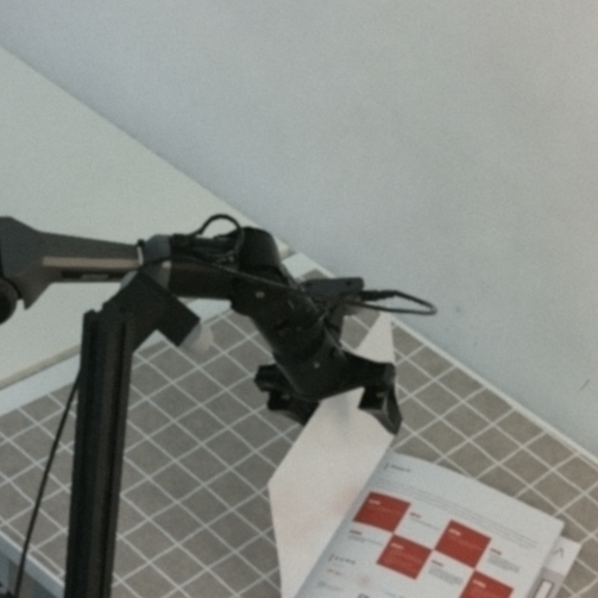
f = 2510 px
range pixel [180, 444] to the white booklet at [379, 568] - 0.27 m
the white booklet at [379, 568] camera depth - 2.57 m
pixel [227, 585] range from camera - 2.55 m
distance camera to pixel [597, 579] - 2.62 m
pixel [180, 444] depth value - 2.69 m
